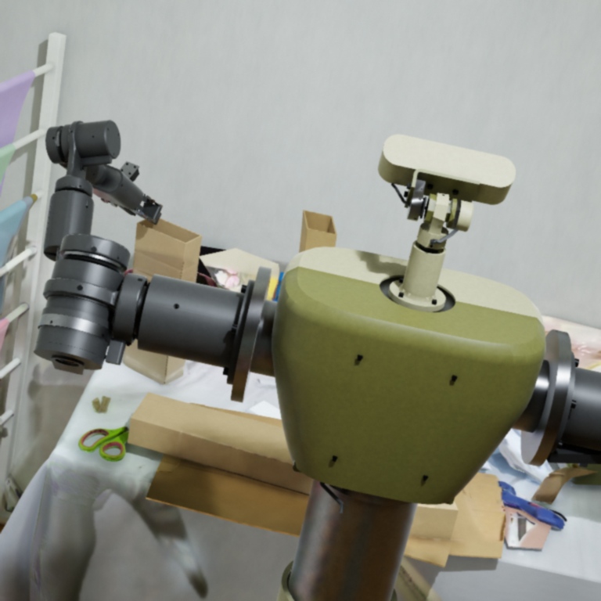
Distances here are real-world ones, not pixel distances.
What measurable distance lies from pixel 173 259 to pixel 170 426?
12.28 inches

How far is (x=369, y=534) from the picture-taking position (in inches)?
64.81

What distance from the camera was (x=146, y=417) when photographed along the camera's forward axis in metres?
2.223

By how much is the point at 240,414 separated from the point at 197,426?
0.180m

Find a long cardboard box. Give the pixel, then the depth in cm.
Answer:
(248, 457), 219.5 cm

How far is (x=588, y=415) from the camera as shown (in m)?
1.573

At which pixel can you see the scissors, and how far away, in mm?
[112, 437], 2269 mm

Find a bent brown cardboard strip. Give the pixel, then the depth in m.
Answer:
[561,476], 2.398 m

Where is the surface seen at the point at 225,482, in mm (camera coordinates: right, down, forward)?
(-123, 299, 2193)

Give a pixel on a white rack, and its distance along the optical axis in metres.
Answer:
(23, 335), 2.959 metres

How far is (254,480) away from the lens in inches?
87.14

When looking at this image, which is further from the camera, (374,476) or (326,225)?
(326,225)

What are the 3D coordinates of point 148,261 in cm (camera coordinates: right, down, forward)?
(-27.1, -6.9, 237.7)

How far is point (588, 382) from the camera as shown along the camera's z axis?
1.585 metres

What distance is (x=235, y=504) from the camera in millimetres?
2143

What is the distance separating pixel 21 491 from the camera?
3.141 m

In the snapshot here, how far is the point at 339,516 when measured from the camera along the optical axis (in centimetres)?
164.6

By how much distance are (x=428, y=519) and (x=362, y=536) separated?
556 millimetres

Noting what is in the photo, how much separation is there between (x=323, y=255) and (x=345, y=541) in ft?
1.170

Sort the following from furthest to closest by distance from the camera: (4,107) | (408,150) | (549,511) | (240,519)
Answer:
(4,107) > (549,511) > (240,519) > (408,150)

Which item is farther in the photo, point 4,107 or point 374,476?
point 4,107

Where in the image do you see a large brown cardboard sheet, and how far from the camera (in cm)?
(248, 493), 217.8 cm
